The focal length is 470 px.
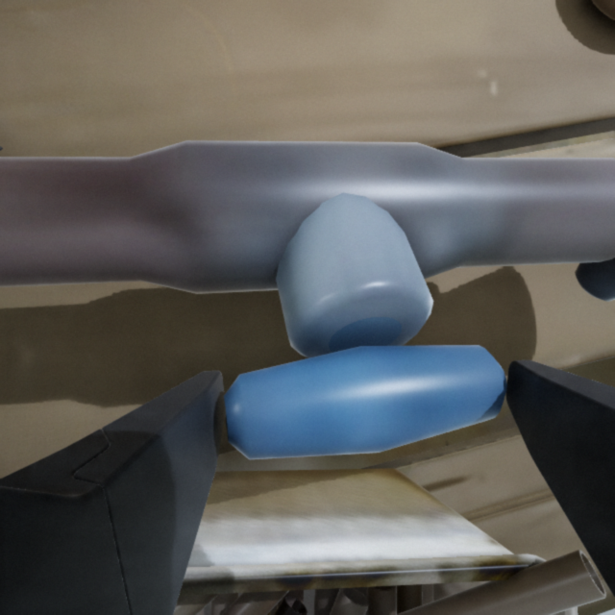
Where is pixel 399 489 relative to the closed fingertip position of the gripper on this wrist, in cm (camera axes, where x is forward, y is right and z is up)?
(27.4, 6.3, -12.9)

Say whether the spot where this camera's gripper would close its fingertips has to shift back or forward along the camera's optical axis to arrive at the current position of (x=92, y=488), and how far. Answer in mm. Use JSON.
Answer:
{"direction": "back", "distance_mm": 54}

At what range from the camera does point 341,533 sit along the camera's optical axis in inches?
11.35

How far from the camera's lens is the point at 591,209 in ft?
0.39

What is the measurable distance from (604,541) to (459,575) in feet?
0.61

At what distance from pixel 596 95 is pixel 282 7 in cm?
13.6

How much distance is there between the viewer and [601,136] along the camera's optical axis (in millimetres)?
985

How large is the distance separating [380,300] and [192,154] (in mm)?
51

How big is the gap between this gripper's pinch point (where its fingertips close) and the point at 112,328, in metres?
0.10

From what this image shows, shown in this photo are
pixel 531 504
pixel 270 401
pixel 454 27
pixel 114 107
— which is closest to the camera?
pixel 270 401

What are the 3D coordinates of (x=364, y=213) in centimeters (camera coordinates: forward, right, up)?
(10.0, 1.2, 2.0)

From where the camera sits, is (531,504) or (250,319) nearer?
(250,319)

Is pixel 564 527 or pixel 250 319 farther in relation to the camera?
pixel 564 527

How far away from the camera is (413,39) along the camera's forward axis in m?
0.19

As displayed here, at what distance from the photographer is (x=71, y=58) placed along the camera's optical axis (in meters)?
0.17

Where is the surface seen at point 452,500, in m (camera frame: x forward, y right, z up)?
(0.463, 0.142, -0.189)

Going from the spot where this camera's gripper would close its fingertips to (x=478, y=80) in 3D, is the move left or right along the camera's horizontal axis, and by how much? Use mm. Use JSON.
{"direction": "right", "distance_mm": 59}

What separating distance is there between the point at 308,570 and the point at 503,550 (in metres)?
0.12

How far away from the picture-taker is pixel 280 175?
0.10 m

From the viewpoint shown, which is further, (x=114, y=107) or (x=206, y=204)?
(x=114, y=107)

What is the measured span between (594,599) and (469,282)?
16.3 cm

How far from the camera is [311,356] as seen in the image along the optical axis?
4.16 inches

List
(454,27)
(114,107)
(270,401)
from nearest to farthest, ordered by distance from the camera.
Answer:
1. (270,401)
2. (114,107)
3. (454,27)

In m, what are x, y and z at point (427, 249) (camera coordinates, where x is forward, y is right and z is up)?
(0.110, 0.028, 0.014)

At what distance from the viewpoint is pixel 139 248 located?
10.1 centimetres

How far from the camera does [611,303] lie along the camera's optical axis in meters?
0.20

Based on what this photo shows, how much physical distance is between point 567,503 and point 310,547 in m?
0.21
